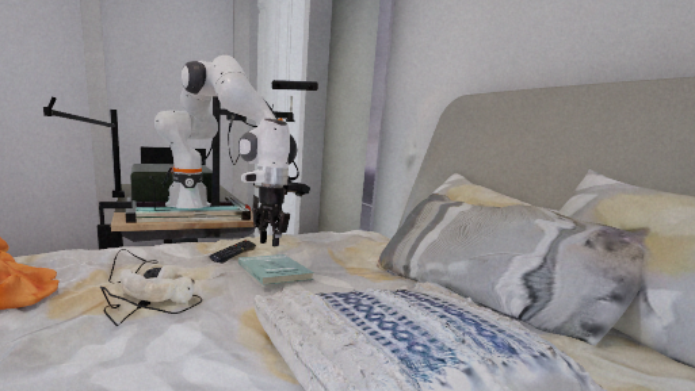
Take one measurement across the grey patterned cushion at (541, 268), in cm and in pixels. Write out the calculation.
Actual size ≈ 64.0 cm
Endpoints: (400, 227), (635, 295)
Size in pixels = √((635 - 400)² + (295 - 227)²) = 245 px
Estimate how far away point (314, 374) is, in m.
0.68
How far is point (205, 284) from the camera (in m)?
1.18
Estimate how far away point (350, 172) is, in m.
3.01
